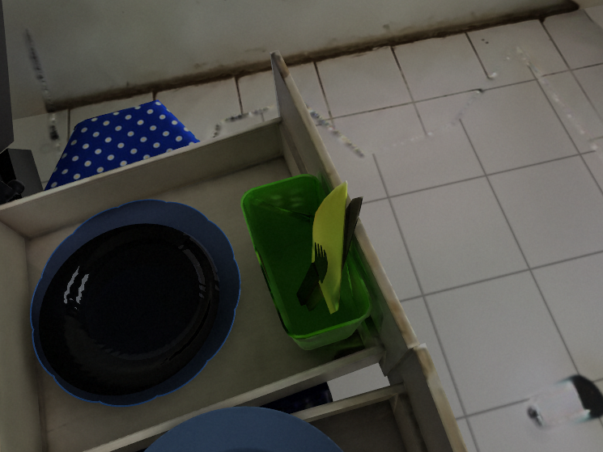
nearer item, the surface at (188,162) vs the black fork at pixel (317,272) ... The black fork at pixel (317,272)
the blue plate at pixel (146,337) camera depth ... 561 millimeters
the surface at (265,398) z distance from camera ... 511 millimeters
depth at the surface at (188,186) ... 678 millimeters
camera proximity the surface at (187,389) vs the surface at (415,442) ... The surface at (415,442)
lens-to-surface at (292,90) distance ... 526 millimeters
